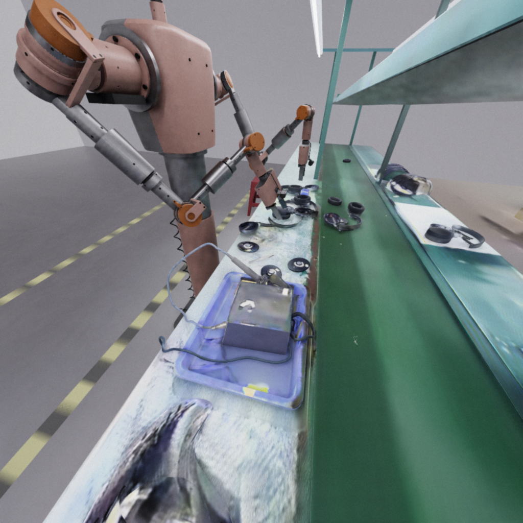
**The blue plastic tray @ (234, 374) — depth? I need it in millimeters. Digits only.**
472

**The black headphones @ (254, 225) — depth? I need it in millimeters. Digits only.**
1031

**The grey soldering station — depth? I need it in millimeters. Digits only.**
466

**The black headphone @ (302, 198) — depth? I need it in millimeters. Digits only.**
1299

